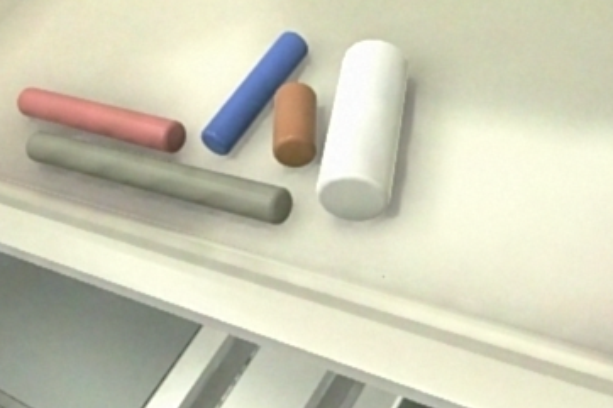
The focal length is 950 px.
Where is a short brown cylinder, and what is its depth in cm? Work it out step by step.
Position in the image: (290, 146)
Edges: (294, 82), (294, 167)
Apparent size = 167 - 82 = 85 px
Physical size: about 2.4 cm
Depth = focal length * physical size / apparent size = 950 * 2.4 / 85 = 26.8 cm
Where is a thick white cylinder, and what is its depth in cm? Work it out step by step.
Position in the image: (366, 136)
Edges: (328, 125), (399, 135)
Apparent size = sqrt((399 - 328)^2 + (135 - 125)^2) = 72 px
Physical size: about 1.8 cm
Depth = focal length * physical size / apparent size = 950 * 1.8 / 72 = 23.8 cm
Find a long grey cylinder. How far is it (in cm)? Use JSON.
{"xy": [259, 204], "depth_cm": 23.9}
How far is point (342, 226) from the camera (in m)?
0.235
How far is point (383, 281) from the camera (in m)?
0.218
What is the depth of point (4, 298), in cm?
26.8
